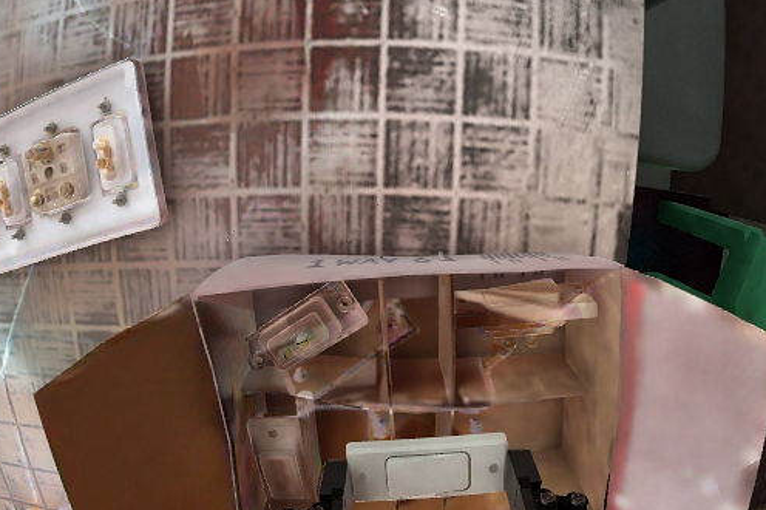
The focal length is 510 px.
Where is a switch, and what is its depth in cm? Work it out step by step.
Position in the image: (320, 328)
Opposite edges: (288, 308), (316, 353)
Apparent span = sqrt((316 - 288)^2 + (353 - 308)^2) = 53 px
Physical span ≈ 2.3 cm
Distance = focal length * physical span / apparent span = 510 * 2.3 / 53 = 22.1 cm
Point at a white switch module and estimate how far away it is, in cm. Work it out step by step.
Position in the image: (470, 462)
Opposite edges: (349, 473), (506, 462)
Apparent span = sqrt((506 - 349)^2 + (473 - 462)^2) = 157 px
Physical span ≈ 5.6 cm
Distance = focal length * physical span / apparent span = 510 * 5.6 / 157 = 18.2 cm
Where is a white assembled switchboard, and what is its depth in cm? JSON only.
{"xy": [50, 150], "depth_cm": 18.9}
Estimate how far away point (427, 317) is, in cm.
23.6
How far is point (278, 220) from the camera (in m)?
0.222
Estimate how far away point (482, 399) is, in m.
0.204
